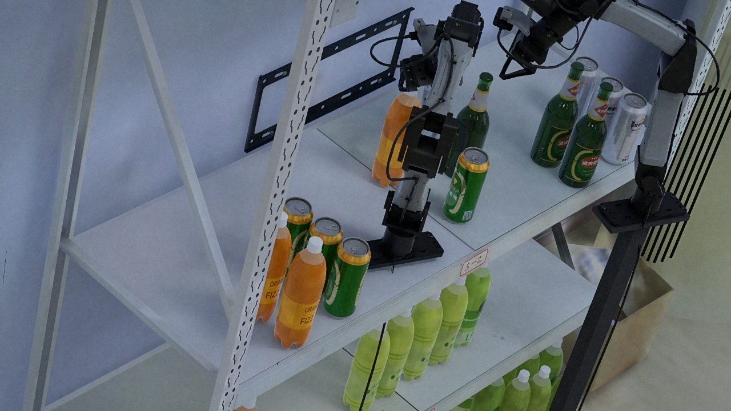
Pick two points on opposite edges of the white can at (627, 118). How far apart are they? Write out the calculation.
Actual size ≈ 16.8 cm
Edges: (611, 163), (637, 93)
Size in pixels = √((637 − 611)² + (163 − 93)²) = 75 px
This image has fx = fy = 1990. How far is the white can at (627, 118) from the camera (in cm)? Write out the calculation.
Distance from the camera = focal length × actual size / size in pixels = 1990 × 16.8 / 75 = 445.8 cm
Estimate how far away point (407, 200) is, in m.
3.89
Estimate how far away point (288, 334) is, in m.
3.75
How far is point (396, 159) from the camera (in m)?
4.18
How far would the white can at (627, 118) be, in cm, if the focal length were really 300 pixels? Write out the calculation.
Distance from the camera = focal length × actual size / size in pixels = 300 × 16.8 / 75 = 67.2 cm
